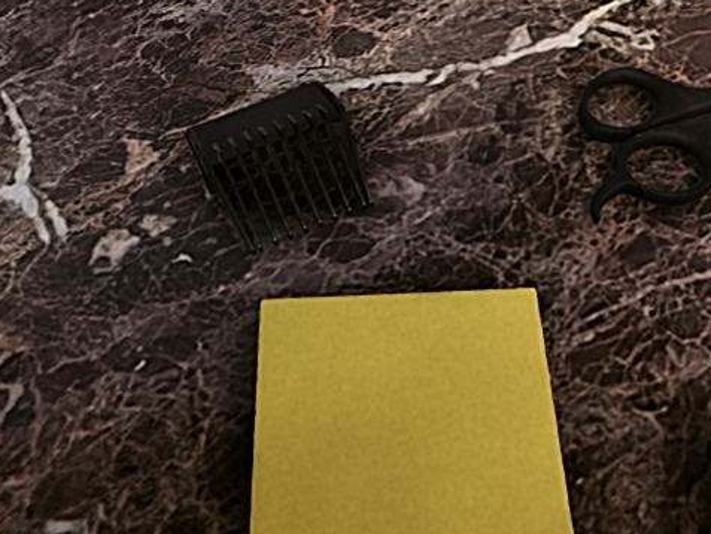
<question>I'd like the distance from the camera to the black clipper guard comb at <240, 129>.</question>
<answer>~223 mm</answer>
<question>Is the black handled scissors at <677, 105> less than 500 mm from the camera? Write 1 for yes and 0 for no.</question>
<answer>1</answer>
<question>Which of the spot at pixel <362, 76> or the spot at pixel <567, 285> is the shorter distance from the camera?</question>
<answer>The spot at pixel <567, 285></answer>
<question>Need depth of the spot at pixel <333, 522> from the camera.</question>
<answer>~147 mm</answer>
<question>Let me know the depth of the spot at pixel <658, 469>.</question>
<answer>~175 mm</answer>
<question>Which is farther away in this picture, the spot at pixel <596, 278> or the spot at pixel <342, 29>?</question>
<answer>The spot at pixel <342, 29></answer>
